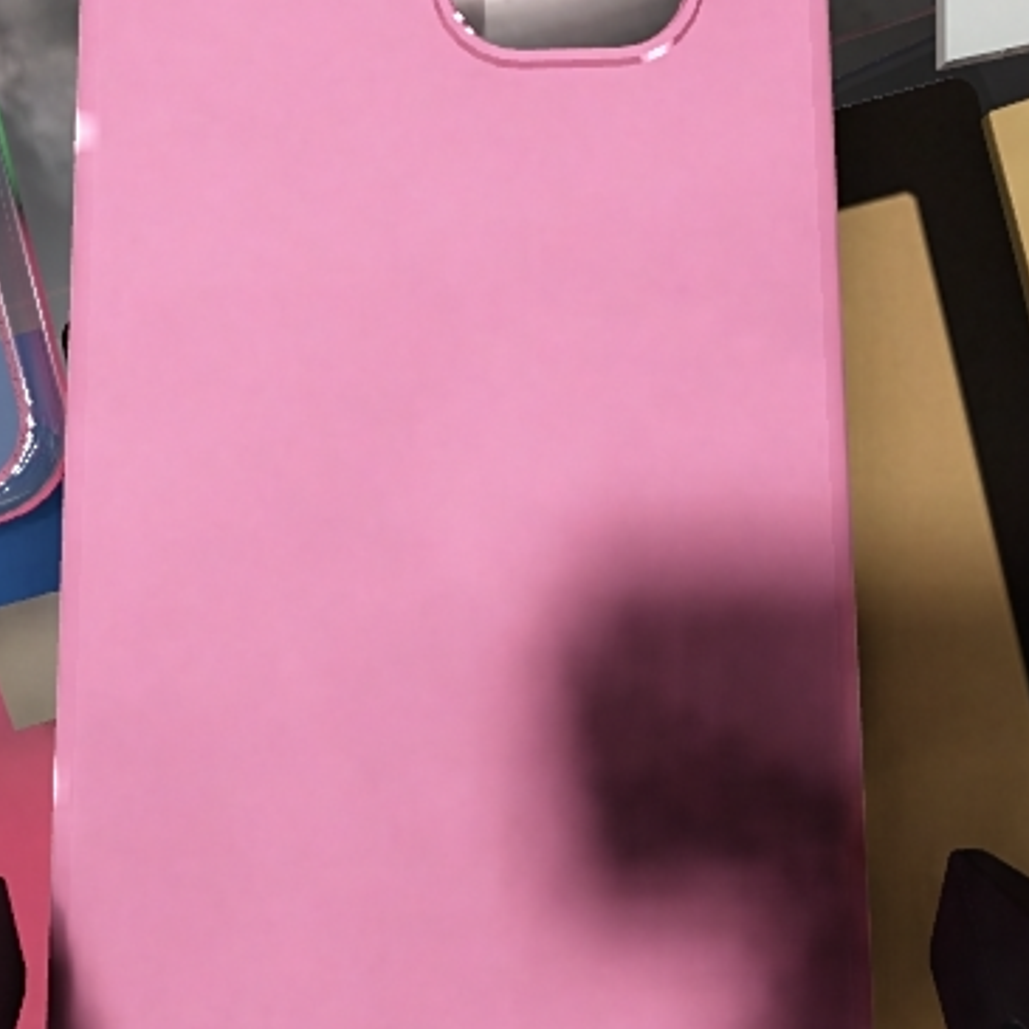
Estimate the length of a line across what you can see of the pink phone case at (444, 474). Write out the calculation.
Real size ≈ 7.8 cm
Edge pixels: (64, 469), (848, 481)
Size in the image = sqrt((848 - 64)^2 + (481 - 469)^2) = 784 px
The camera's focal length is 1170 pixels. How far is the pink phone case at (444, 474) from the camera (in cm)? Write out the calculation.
Distance from the camera = focal length * real size / size in the image = 1170 * 7.8 / 784 = 11.6 cm
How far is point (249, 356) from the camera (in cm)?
11.7
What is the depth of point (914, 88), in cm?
13.0
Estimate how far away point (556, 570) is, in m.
0.116
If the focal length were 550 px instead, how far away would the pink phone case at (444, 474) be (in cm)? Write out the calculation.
Distance from the camera = focal length * real size / size in the image = 550 * 7.8 / 784 = 5.5 cm
